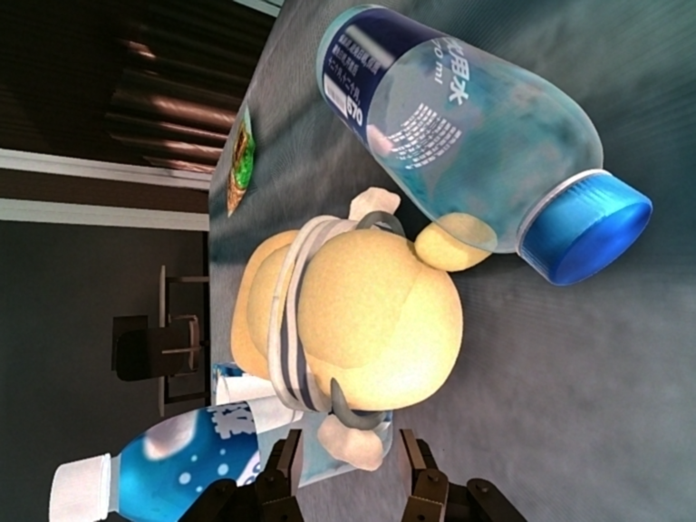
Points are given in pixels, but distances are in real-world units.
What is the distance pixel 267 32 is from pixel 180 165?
50.5 centimetres

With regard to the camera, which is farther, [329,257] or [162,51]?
[162,51]

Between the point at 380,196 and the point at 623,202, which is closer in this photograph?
the point at 623,202

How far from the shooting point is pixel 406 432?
0.603 feet

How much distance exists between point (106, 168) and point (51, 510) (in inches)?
46.20

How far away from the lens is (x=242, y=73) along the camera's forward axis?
3.315 feet

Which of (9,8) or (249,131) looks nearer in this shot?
(249,131)

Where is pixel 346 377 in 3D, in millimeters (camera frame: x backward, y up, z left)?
(-164, -55, 1)

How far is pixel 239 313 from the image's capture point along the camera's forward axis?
0.759ft

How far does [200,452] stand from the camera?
19.1cm

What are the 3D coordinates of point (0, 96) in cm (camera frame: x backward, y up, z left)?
(-87.4, 41.2, 87.0)

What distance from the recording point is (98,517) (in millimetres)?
178

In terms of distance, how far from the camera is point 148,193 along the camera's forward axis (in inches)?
51.60

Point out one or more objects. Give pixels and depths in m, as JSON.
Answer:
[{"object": "clear water bottle", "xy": [489, 127], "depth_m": 0.114}, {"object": "yellow plush toy", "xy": [383, 346], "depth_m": 0.157}]

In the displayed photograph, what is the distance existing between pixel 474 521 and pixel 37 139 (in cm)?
131.5

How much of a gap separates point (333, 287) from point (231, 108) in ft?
3.573

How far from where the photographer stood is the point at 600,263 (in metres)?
0.118

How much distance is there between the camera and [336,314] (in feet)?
0.531
